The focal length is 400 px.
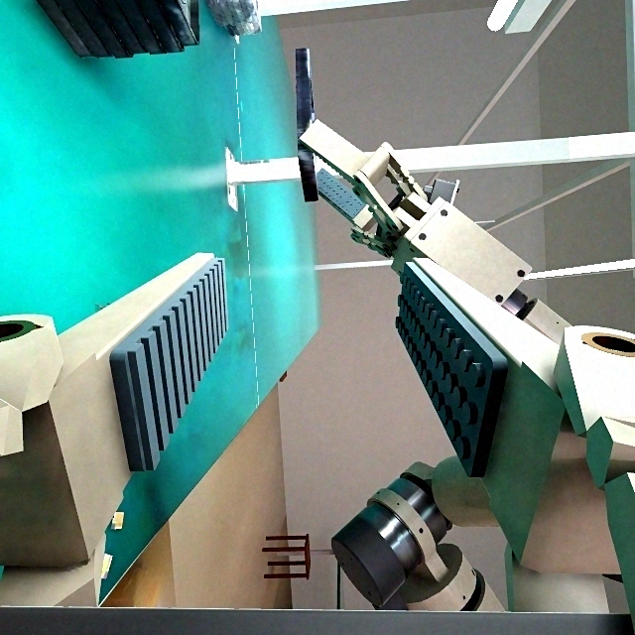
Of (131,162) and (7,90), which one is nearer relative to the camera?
(7,90)

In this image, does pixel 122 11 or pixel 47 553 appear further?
pixel 122 11

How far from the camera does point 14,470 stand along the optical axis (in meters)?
0.040

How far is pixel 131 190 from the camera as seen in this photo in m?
0.353

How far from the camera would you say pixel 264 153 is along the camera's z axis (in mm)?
1046

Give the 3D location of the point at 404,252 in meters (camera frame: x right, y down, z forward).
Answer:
(0.066, -0.049, 0.303)

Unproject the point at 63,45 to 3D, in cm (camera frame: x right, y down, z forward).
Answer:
(-17.4, -18.6, 27.4)

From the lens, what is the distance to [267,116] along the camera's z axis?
1131 mm

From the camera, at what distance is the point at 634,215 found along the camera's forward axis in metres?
0.756

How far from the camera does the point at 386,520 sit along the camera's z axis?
0.418m

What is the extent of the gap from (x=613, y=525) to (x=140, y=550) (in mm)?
394

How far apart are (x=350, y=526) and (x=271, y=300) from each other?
669 millimetres

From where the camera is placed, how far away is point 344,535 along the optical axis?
416mm

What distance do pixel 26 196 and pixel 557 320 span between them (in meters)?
0.352

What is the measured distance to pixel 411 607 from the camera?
0.411m

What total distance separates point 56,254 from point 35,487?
0.260 meters

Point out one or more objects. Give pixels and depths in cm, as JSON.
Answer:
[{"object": "dark rectangular housing", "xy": [304, 67], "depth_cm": 34.0}, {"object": "stack housing", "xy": [74, 9], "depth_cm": 25.3}]
